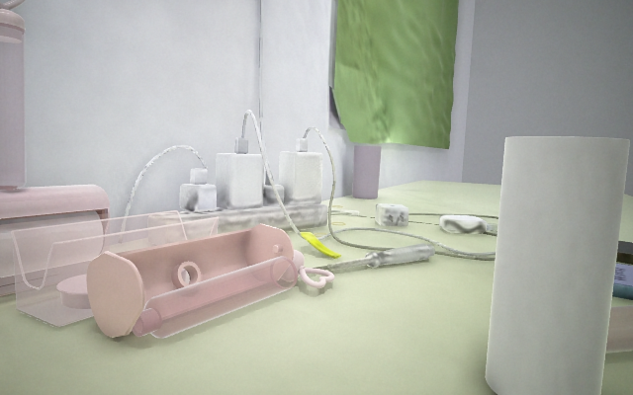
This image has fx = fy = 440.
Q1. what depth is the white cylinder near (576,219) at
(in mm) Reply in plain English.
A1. About 148 millimeters.

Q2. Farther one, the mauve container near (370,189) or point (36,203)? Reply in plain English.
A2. The mauve container near (370,189) is more distant.

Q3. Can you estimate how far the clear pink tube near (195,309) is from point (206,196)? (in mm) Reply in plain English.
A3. ~235 millimeters

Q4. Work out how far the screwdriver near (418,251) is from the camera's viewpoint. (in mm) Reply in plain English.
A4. Its depth is about 371 millimeters.

